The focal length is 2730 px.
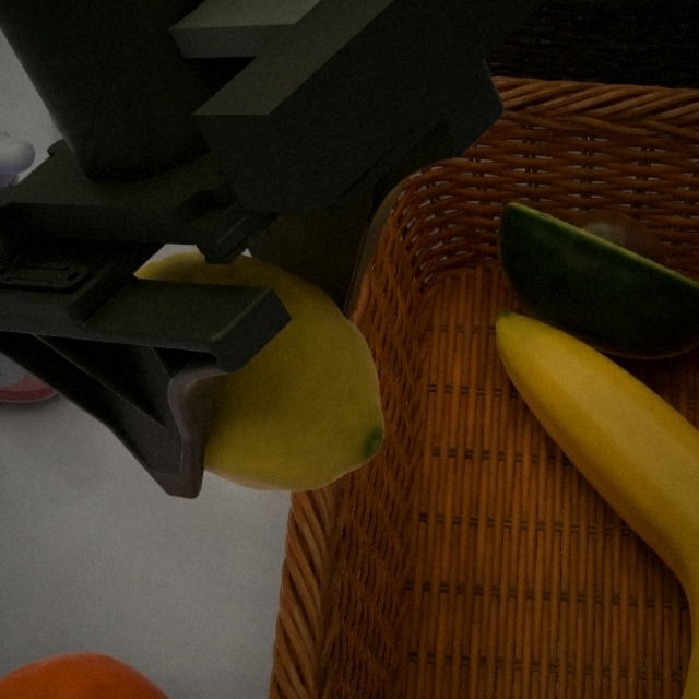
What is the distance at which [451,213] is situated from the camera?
98.8 centimetres

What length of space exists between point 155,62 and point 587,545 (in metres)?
0.34

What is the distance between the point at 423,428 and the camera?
95.3 cm

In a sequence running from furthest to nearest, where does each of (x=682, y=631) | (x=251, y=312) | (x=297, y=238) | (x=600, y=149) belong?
(x=600, y=149) > (x=682, y=631) > (x=297, y=238) > (x=251, y=312)

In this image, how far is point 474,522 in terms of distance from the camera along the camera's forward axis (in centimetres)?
92.7

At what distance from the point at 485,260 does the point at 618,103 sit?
79 mm

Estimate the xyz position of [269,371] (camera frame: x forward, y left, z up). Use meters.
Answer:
(0.692, 0.020, -0.006)

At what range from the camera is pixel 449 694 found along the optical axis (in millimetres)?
882

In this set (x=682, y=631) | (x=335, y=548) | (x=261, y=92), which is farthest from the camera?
(x=682, y=631)

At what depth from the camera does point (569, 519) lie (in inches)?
36.49

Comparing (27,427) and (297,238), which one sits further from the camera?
(27,427)

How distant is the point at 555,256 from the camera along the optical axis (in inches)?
36.77

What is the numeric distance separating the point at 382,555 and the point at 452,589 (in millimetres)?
31

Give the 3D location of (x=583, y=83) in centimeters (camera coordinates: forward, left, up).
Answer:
(96.8, -8.3, 9.4)

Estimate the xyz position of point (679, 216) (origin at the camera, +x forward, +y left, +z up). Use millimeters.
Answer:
(986, -119, 48)

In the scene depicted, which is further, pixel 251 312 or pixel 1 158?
pixel 1 158

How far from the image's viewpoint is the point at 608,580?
2.988 ft

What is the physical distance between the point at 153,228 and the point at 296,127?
82mm

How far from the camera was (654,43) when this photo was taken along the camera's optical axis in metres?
1.03

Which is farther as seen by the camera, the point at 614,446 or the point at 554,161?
the point at 554,161

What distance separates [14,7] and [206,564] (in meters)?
0.33

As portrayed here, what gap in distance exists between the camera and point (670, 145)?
0.97 m

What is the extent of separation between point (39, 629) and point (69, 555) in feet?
0.10
